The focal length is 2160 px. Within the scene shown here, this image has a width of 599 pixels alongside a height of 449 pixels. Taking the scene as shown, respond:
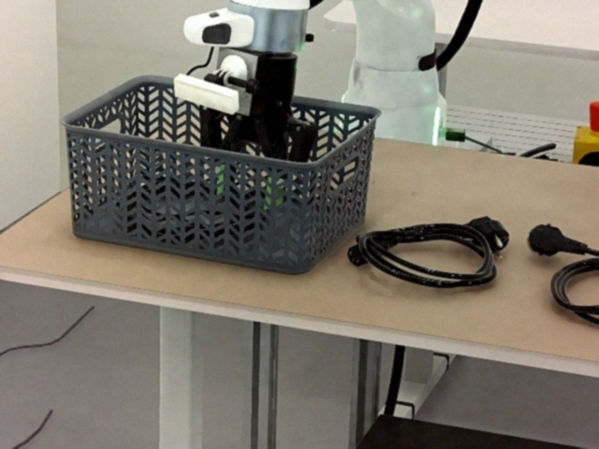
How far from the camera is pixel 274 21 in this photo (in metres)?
2.303

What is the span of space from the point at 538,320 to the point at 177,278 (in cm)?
38.5

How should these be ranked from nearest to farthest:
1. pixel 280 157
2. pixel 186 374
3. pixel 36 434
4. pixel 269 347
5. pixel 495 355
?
pixel 495 355 → pixel 280 157 → pixel 186 374 → pixel 269 347 → pixel 36 434

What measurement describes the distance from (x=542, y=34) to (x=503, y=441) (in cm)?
69.1

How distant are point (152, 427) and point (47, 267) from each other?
5.733ft

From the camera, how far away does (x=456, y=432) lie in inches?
137.47

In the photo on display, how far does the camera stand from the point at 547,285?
2299 millimetres

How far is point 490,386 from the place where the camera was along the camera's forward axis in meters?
4.240

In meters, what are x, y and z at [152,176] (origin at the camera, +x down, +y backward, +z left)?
(-0.052, -2.327, 0.159)

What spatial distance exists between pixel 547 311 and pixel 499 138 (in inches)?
41.22

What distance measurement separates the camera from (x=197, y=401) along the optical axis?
2630mm

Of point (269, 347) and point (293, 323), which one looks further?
point (269, 347)

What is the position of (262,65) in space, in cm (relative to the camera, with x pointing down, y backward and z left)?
(-17.1, -231.0, 4.0)

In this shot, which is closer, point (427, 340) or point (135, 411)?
point (427, 340)

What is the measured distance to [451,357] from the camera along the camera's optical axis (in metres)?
4.298

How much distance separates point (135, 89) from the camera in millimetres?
2516

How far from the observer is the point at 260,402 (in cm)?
303.0
